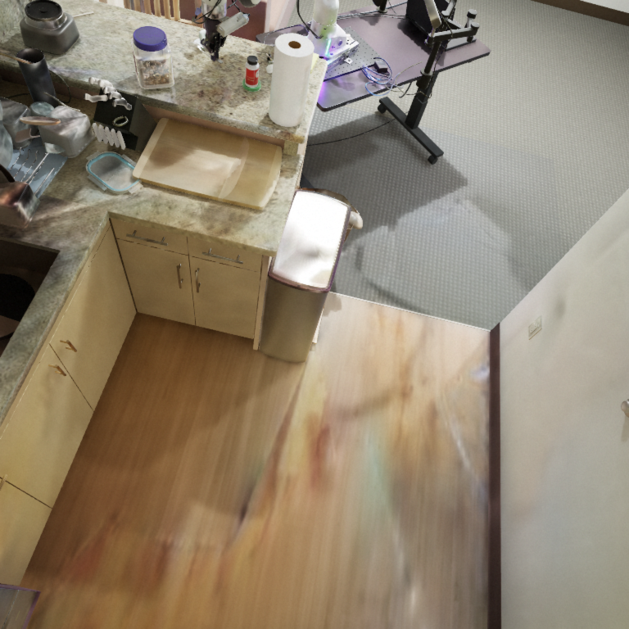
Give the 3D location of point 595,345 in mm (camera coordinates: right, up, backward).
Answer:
(989, -108, -1805)

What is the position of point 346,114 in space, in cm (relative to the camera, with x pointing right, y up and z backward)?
(21.4, 136.1, -348.0)

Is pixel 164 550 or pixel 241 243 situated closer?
pixel 241 243

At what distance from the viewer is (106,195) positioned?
5.771 feet

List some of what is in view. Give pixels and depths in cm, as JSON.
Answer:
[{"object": "rectangular wooden board", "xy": [245, 158], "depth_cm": 192.0}, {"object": "dark grey appliance", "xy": [60, 36], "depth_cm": 186.5}, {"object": "clear jar", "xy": [151, 73], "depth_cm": 184.0}, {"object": "pedal bin", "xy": [305, 244], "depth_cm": 202.9}, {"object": "white paper towel roll", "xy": [291, 112], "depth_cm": 185.5}, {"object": "knife block", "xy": [125, 119], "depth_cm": 172.1}]

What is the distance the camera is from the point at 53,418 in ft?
5.762

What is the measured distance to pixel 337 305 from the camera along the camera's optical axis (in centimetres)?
270.1

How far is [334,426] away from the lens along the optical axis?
236.9 cm

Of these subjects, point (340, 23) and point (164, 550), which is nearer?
point (164, 550)

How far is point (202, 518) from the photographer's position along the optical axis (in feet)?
6.860

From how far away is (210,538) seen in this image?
2057mm

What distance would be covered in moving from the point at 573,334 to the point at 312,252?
3.447ft

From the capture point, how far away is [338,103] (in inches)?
93.50

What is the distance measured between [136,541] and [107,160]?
4.772 feet

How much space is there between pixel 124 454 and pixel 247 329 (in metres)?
0.746

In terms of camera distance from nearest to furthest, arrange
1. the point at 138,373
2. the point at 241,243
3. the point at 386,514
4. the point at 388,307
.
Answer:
the point at 241,243 < the point at 386,514 < the point at 138,373 < the point at 388,307

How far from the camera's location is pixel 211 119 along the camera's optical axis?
1.892 m

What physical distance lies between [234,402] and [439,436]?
38.42 inches
